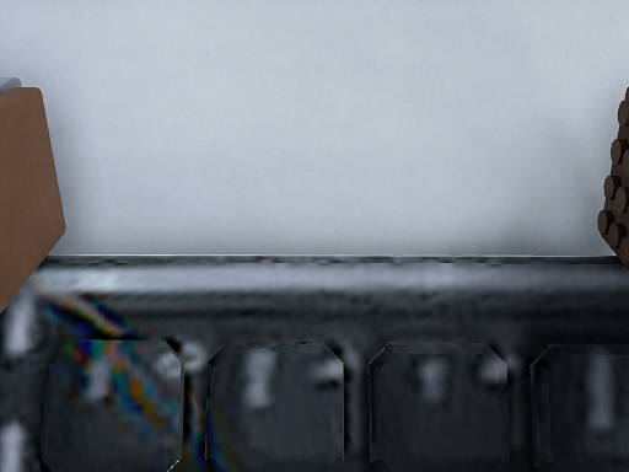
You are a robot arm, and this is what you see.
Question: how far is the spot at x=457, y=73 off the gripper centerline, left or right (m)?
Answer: Right 0.019 meters.

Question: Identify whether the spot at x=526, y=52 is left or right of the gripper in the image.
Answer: Right.

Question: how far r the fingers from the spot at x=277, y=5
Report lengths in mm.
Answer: 24 millimeters.

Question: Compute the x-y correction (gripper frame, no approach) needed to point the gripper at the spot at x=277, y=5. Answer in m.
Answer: Left 0.008 meters, up 0.016 meters.

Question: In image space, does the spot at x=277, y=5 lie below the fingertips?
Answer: No.

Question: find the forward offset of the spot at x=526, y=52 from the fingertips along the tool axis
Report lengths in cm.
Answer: 1.1 centimeters.

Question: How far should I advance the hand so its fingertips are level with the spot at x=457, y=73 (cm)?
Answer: 1.0 centimeters.

